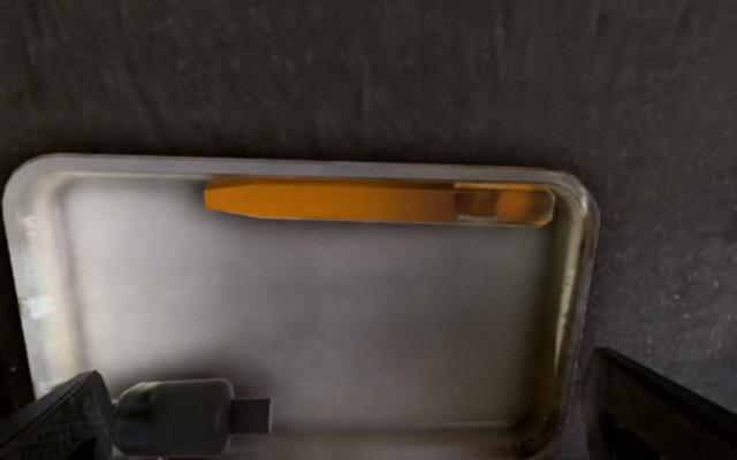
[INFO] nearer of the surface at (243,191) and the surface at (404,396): the surface at (243,191)
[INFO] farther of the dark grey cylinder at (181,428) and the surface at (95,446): the dark grey cylinder at (181,428)
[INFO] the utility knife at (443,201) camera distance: 12.8cm
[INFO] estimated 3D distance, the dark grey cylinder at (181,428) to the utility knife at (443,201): 9.1cm
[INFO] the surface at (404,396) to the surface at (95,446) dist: 9.2cm
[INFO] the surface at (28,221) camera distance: 12.1cm
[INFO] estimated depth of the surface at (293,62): 12.6cm
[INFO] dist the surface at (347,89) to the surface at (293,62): 1.5cm
